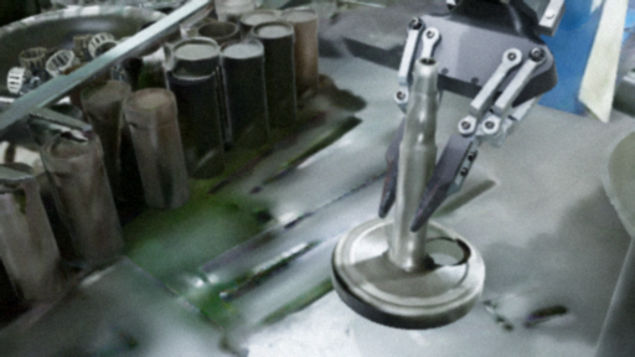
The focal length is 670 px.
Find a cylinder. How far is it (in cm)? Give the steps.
Position in the image: (92, 241)
Edges: (65, 131), (108, 259)
Apparent span = √((108 − 65)² + (259 − 131)²) = 135 px
Physical span ≈ 10.2 cm
Distance from the camera = focal length × physical span / apparent span = 670 × 10.2 / 135 = 50.6 cm
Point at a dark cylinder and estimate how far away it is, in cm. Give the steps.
Position in the image: (185, 62)
Edges: (172, 57), (220, 57)
Apparent span = 220 − 172 = 48 px
Physical span ≈ 3.9 cm
Distance from the camera = focal length × physical span / apparent span = 670 × 3.9 / 48 = 54.4 cm
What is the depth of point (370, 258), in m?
0.425
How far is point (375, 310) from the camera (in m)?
0.389
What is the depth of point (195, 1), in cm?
65.1
